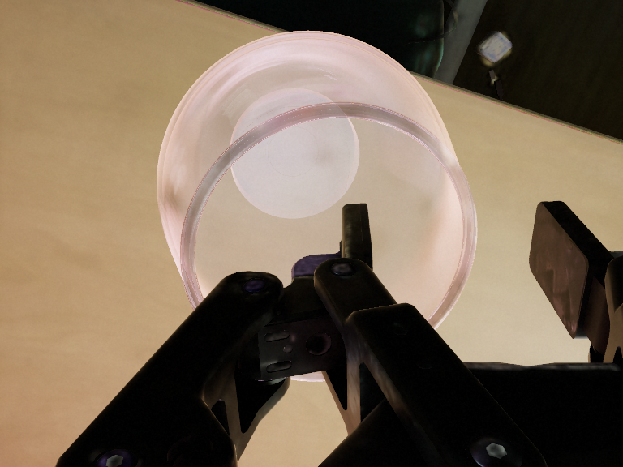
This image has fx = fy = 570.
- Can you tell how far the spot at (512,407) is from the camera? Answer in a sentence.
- The range from the camera to the spot at (512,407) is 3.4 inches.
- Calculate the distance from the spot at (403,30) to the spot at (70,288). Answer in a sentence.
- The actual distance between the spot at (403,30) and the spot at (70,288) is close to 28.9 inches.
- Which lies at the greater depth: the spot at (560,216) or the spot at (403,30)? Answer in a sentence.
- Seen from the camera, of the spot at (560,216) and the spot at (403,30) the further one is the spot at (403,30).
